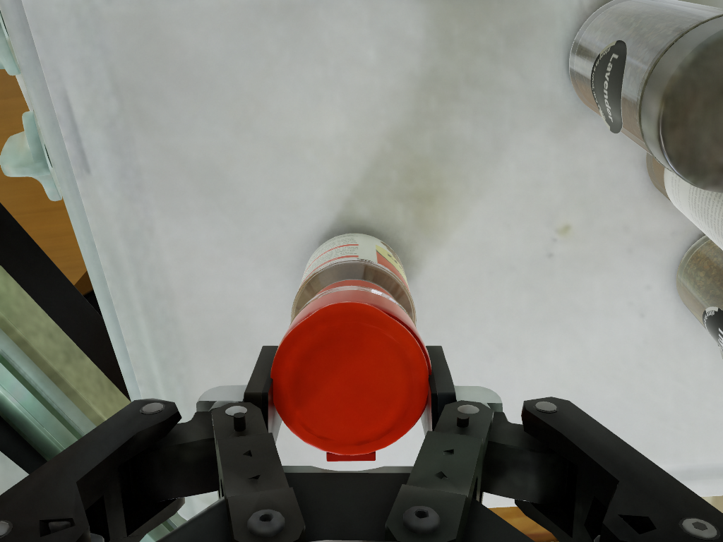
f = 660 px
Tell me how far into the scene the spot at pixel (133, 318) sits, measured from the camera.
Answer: about 30.6 centimetres
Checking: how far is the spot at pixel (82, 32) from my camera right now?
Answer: about 25.0 centimetres
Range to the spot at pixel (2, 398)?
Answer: about 42.6 centimetres
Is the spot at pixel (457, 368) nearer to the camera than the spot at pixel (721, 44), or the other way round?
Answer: the spot at pixel (721, 44)
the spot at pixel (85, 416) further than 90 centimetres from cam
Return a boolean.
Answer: false
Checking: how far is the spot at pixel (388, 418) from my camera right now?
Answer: about 18.3 centimetres
